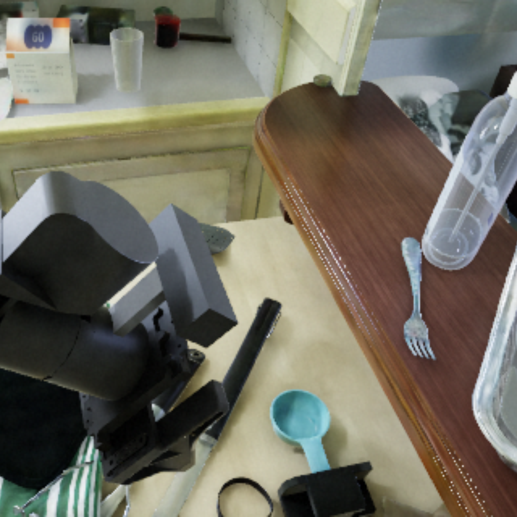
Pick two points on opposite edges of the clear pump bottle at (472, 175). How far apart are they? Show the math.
Real size ≈ 6.4 cm
Opposite edges: (454, 165), (508, 195)
Apparent size = √((508 − 454)² + (195 − 165)²) = 62 px
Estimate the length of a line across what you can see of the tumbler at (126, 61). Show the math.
Real size ≈ 14.2 cm
Opposite edges: (126, 27), (126, 93)
Apparent size = 93 − 27 = 66 px
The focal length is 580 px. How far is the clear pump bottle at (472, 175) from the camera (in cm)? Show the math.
Depth = focal length × real size / apparent size = 580 × 6.4 / 62 = 59.9 cm
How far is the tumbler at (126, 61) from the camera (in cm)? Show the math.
Depth = focal length × real size / apparent size = 580 × 14.2 / 66 = 124.8 cm
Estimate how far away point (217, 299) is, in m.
0.319
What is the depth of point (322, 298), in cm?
87.5
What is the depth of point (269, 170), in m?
0.885
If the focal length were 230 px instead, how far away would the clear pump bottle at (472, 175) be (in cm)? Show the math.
Depth = focal length × real size / apparent size = 230 × 6.4 / 62 = 23.7 cm
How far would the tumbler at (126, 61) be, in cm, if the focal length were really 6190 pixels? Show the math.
Depth = focal length × real size / apparent size = 6190 × 14.2 / 66 = 1331.8 cm
